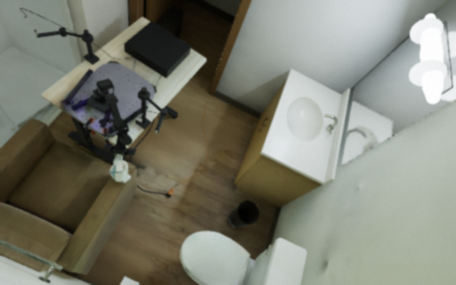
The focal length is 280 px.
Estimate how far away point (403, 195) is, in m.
1.298
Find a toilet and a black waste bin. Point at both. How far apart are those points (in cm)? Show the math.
Toilet: pixel (198, 258), depth: about 196.5 cm
Black waste bin: pixel (250, 215), depth: about 259.2 cm
Gap across the image: about 44.8 cm
Depth gap = 259.2 - 196.5 = 62.7 cm
Distance = sqrt(gap across the image^2 + depth gap^2) = sqrt(44.8^2 + 62.7^2) = 77.1 cm
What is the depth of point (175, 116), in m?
2.863
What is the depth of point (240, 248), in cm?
208.1
